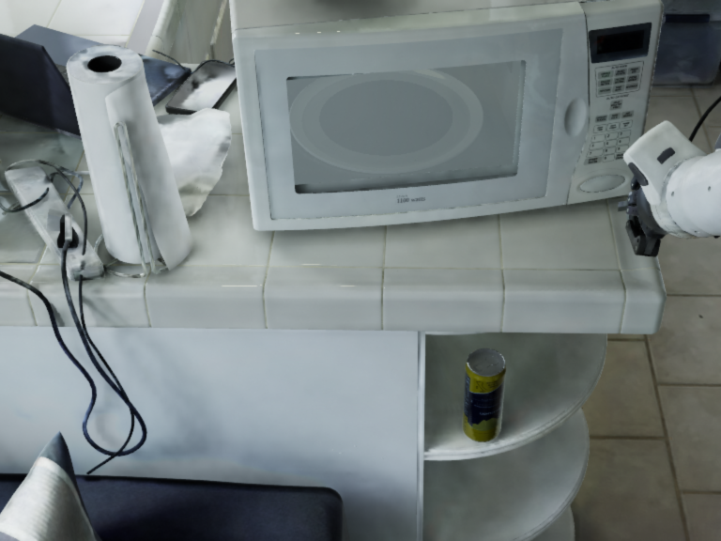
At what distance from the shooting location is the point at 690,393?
2549mm

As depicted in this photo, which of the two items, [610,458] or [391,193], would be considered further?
[610,458]

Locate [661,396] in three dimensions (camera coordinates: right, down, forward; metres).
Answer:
(0.678, 0.284, 2.543)

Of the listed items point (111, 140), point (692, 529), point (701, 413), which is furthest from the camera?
point (701, 413)

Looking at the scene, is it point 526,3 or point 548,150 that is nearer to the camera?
point 526,3

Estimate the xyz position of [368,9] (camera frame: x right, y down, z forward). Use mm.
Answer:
(10, -317, 1377)

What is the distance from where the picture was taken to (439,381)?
1.761 m

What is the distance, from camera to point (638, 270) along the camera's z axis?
1466mm

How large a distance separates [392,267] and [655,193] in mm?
389

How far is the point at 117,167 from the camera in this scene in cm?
139.0

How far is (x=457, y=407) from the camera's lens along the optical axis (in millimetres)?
1721

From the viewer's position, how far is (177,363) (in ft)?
5.127

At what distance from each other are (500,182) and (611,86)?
0.189 metres

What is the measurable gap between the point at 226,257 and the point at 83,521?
0.381 m

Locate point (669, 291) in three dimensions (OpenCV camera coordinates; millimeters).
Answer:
(770, 53, 2808)

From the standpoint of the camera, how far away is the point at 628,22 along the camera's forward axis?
1.377m

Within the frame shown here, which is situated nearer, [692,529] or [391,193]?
[391,193]

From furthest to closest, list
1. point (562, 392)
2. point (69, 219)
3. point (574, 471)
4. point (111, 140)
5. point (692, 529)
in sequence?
point (692, 529), point (574, 471), point (562, 392), point (69, 219), point (111, 140)

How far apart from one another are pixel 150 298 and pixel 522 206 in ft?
1.676

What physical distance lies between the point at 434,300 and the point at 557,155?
0.254 metres

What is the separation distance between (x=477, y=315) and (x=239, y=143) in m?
0.486

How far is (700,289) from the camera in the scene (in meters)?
2.810

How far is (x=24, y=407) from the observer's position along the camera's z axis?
1638 millimetres
